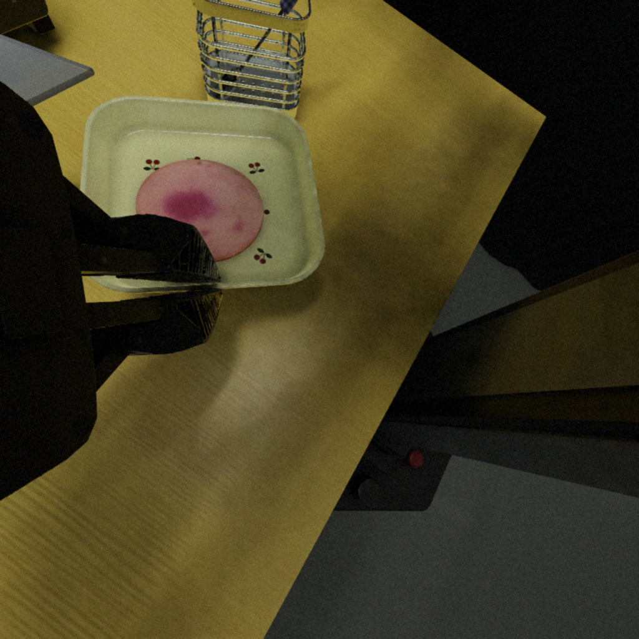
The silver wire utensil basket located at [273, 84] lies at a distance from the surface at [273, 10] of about 16.0 centimeters.
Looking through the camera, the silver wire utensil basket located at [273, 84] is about 34.5 centimeters away.
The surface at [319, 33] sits 40.8 centimeters from the camera.
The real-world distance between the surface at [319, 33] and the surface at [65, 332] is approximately 53.3 centimeters.
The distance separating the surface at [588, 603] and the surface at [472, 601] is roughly 41.6 centimeters.
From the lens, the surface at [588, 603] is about 93.1 centimeters away.
